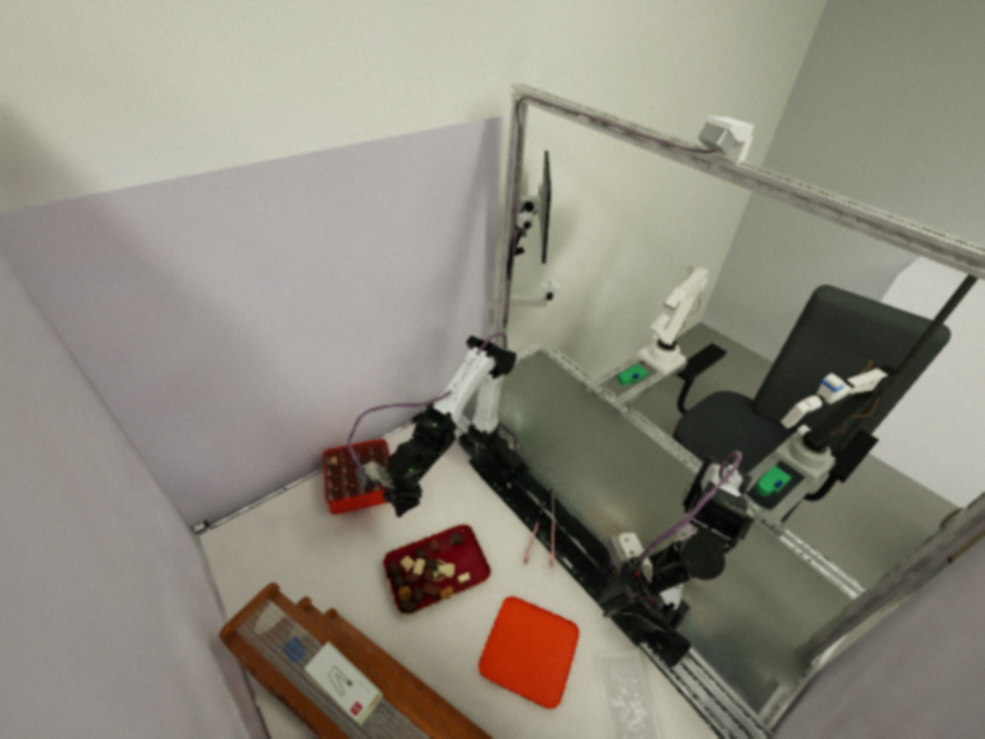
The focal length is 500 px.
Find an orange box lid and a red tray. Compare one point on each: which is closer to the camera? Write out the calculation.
Orange box lid: at (528, 644), depth ≈ 113.4 cm
Red tray: at (470, 562), depth ≈ 126.8 cm
Compare the depths: 113.4 < 126.8
Closer to the camera: orange box lid
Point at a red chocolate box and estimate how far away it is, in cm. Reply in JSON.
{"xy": [334, 505], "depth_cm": 133.2}
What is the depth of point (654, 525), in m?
1.38
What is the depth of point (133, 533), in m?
0.74
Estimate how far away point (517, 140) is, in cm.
123.2
